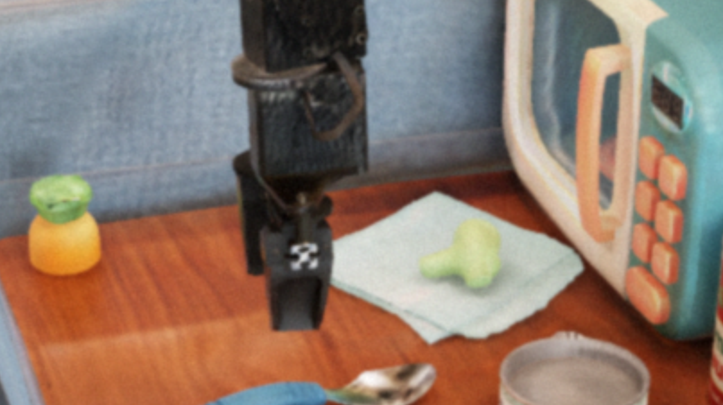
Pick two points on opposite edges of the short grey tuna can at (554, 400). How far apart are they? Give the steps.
Physical size: about 6.5 cm
Edges: (499, 400), (647, 400)
Apparent size = 647 - 499 = 148 px
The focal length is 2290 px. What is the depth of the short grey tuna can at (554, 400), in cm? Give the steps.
Depth = focal length * physical size / apparent size = 2290 * 6.5 / 148 = 100.6 cm
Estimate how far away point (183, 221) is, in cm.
122.9
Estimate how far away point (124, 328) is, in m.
1.134
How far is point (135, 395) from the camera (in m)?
1.080
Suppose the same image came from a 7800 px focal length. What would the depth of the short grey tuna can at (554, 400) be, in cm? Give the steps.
Depth = focal length * physical size / apparent size = 7800 * 6.5 / 148 = 342.6 cm
